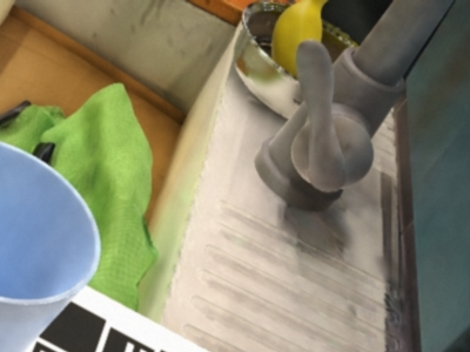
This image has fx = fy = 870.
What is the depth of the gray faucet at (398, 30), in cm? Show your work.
Physical size ~ 2.3 cm
Opposite edges: (380, 18), (422, 46)
Size in the image = sqrt((422 - 380)**2 + (46 - 18)**2) = 50 px
Depth = focal length * physical size / size in the image = 870 * 2.3 / 50 = 40.0 cm
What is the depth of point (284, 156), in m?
0.446
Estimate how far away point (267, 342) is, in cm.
37.0
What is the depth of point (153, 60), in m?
0.629
